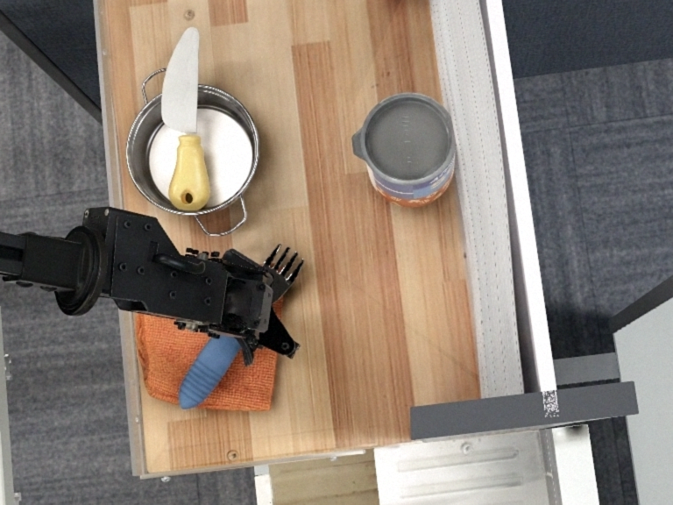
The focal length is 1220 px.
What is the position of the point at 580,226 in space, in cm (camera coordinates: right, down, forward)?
(29.5, -3.1, 148.1)

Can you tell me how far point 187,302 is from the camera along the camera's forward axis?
0.68m

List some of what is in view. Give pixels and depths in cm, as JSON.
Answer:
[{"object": "fork", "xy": [214, 361], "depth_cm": 85.9}, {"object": "toy knife", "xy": [173, 102], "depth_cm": 88.5}]

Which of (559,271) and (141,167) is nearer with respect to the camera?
(141,167)

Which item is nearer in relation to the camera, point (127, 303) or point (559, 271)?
point (127, 303)

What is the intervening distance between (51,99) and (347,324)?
2.662 ft

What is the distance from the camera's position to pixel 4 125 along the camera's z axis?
156.0 cm

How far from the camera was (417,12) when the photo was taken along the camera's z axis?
0.91 m

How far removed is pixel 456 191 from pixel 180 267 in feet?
0.93

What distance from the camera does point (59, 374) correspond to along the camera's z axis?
150.5 centimetres

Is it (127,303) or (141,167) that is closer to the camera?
(127,303)

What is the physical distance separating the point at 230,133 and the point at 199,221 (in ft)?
0.25

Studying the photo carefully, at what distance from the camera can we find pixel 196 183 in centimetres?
88.4

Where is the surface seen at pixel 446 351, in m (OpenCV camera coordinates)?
(0.079, 0.070, 0.874)

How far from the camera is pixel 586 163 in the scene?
1.49m

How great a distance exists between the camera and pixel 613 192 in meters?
1.48

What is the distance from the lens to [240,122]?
90.8 cm

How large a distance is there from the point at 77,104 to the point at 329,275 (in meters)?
0.77
